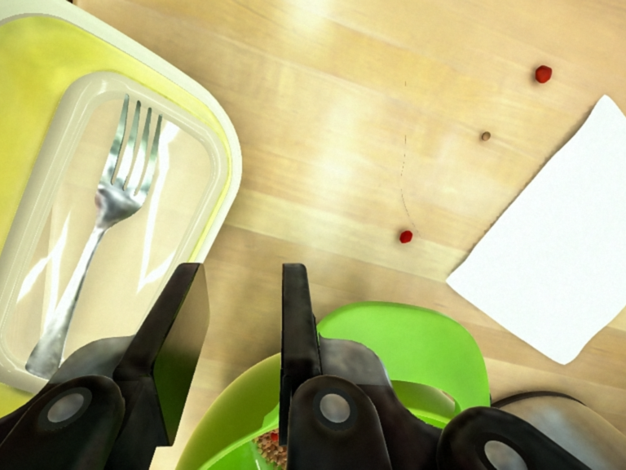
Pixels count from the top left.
Question: Out of the white napkin at (546,298) and the steel fork at (116,199), which one is the farther away? Reply in plain English.
Answer: In terms of distance to the camera, between the white napkin at (546,298) and the steel fork at (116,199) the larger belongs to the white napkin.

Question: How long would a straight line from the steel fork at (116,199) to the white napkin at (546,298) be? Round it. Reply in plain English.
Answer: Measured point to point, the steel fork at (116,199) and the white napkin at (546,298) are 32 cm apart.

Question: Please verify whether the lens is less than 50 cm from pixel (473,328). Answer yes or no.
Answer: yes

Question: In three-dimensional space, how far apart are pixel (551,353) and pixel (291,299)? Round it. Reply in plain English.
Answer: The vector from pixel (551,353) to pixel (291,299) has a length of 29 cm.

Question: Which of these is closer to the viewer: pixel (553,220) or pixel (403,135)? Reply in plain English.
Answer: Of pixel (553,220) and pixel (403,135), the shallower in depth is pixel (403,135).

Question: How far is pixel (473,328) from pixel (403,135)? Round it. Reply in plain English.
Answer: Straight-line distance, pixel (473,328) to pixel (403,135): 16 cm.

Question: Need depth of pixel (291,299) from the camera. Round it. Reply in plain English.
Answer: The depth at pixel (291,299) is 6 cm.

